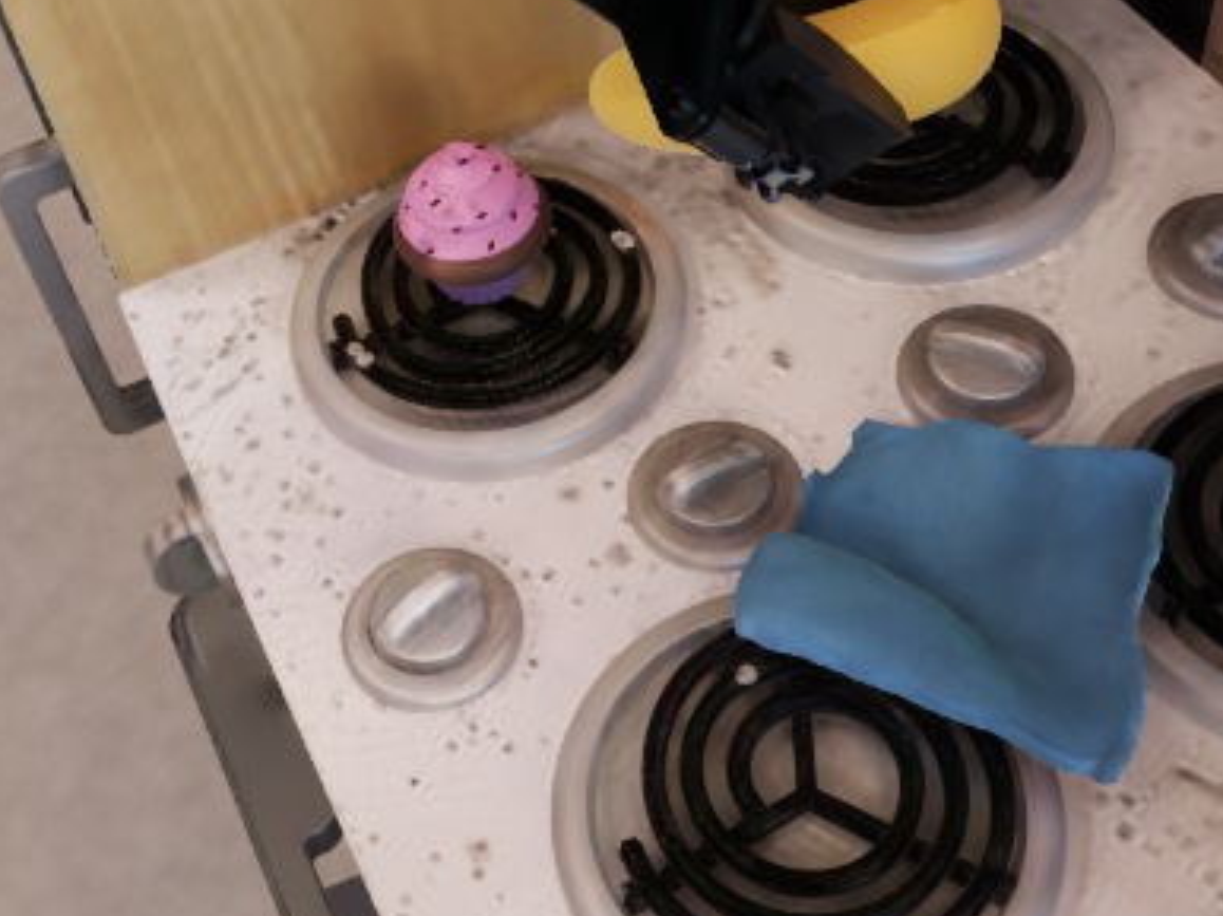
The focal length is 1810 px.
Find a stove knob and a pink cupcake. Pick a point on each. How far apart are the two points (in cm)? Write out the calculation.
Stove knob: at (971, 378), depth: about 55.7 cm
Pink cupcake: at (461, 194), depth: about 55.9 cm
Difference in the image plane: about 16.7 cm
Depth difference = 55.9 - 55.7 = 0.2 cm
Distance = sqrt(difference in the image plane^2 + depth difference^2) = sqrt(16.7^2 + 0.2^2) = 16.7 cm
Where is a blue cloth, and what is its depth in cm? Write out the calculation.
Pixel: (891, 556)
Opposite edges: (804, 485), (1137, 624)
Span in pixels = sqrt((1137 - 804)^2 + (624 - 485)^2) = 361 px
Actual span: about 10.6 cm
Distance from the camera = focal length * actual span / span in pixels = 1810 * 10.6 / 361 = 53.1 cm
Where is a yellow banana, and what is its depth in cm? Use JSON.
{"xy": [923, 58], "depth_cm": 35.9}
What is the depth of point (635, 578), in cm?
53.9
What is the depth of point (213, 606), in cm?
70.8
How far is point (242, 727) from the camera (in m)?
0.67
